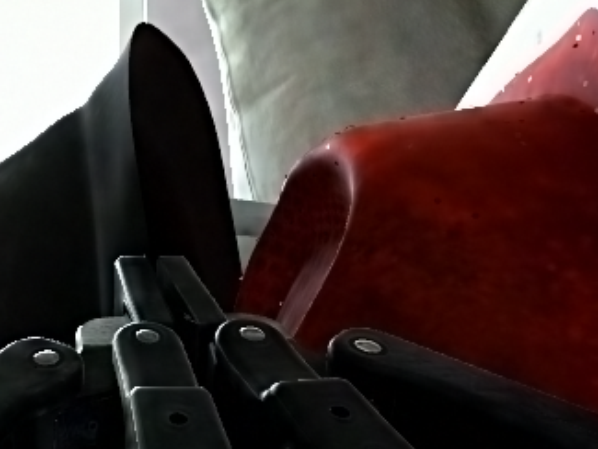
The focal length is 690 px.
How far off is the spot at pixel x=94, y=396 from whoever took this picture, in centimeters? 11.2cm.
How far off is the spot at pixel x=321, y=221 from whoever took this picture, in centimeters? 27.5cm.
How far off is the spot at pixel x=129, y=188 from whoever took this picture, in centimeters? 16.9cm.
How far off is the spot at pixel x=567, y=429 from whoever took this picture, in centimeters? 11.7cm.
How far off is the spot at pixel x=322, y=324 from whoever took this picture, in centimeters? 20.4cm.
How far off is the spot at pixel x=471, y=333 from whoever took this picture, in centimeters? 19.8cm.
